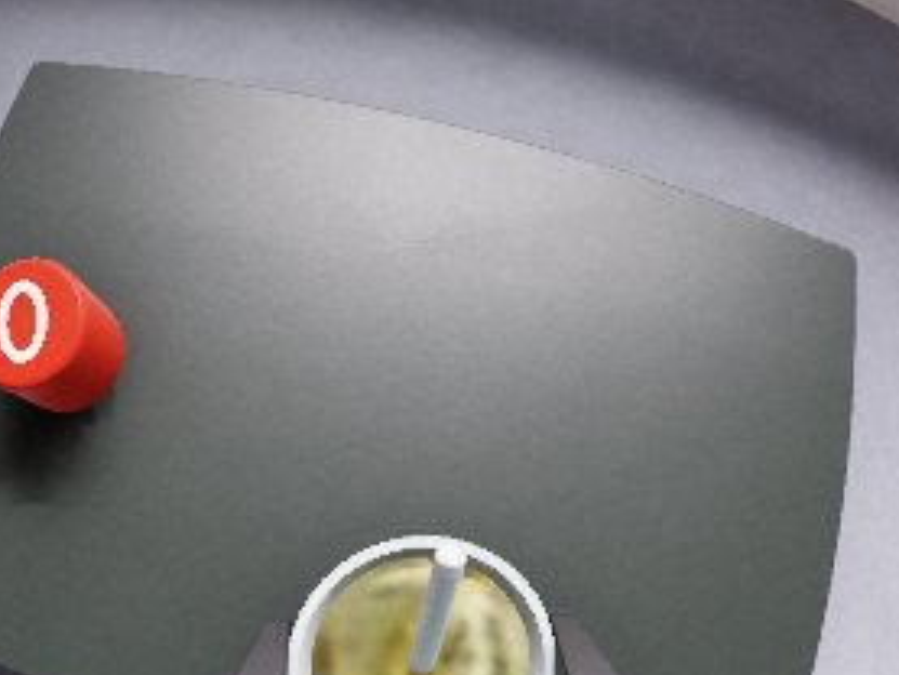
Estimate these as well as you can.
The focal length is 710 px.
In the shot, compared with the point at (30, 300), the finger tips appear lower.
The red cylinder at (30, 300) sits 9.8 cm from the gripper's fingertips.
